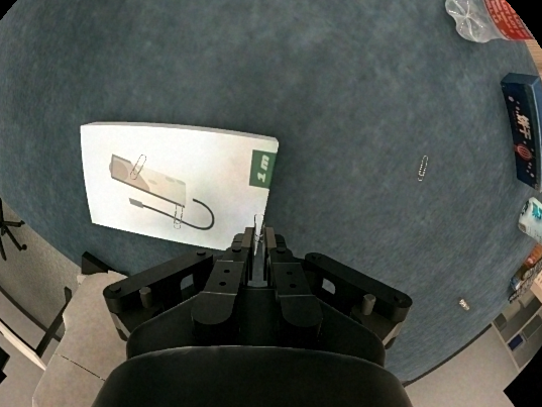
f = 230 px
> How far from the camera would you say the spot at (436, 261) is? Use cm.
25.9 cm
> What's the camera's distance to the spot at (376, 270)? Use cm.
25.9 cm
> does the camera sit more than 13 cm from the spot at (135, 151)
yes
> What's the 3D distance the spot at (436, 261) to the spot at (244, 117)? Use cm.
31.3 cm
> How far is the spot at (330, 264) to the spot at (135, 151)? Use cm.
17.5 cm
